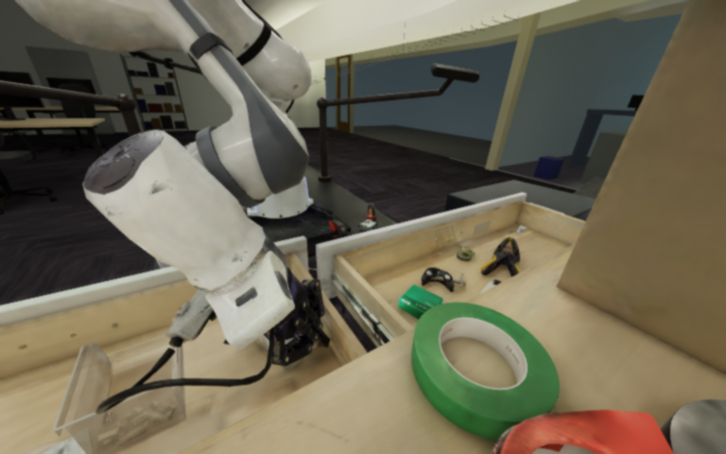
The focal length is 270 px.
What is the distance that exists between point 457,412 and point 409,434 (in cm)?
3.9

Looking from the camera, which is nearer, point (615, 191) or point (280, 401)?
point (280, 401)

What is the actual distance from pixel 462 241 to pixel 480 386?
61.8 centimetres

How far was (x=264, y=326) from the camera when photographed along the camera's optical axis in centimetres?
24.3

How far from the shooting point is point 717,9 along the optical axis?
0.700 ft

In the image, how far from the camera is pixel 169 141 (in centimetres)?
21.4

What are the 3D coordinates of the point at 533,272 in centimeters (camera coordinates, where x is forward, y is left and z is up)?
(39.4, -25.3, -6.8)

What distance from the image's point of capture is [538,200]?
1.14 meters

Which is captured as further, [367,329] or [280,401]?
[367,329]

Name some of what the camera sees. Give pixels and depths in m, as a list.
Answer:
- small black clamp (444,275): 0.597 m
- green tape roll (536,368): 0.223 m

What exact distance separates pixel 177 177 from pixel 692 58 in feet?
1.45

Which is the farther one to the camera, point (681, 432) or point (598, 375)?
point (598, 375)

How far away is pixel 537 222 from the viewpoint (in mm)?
859

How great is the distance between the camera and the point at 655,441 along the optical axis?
0.15 m

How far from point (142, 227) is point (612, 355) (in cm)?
44.6

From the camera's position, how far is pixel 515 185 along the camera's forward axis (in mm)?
1344

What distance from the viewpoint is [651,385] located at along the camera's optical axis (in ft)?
0.79

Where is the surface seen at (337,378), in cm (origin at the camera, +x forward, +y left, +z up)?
(23.6, 2.2, -13.5)
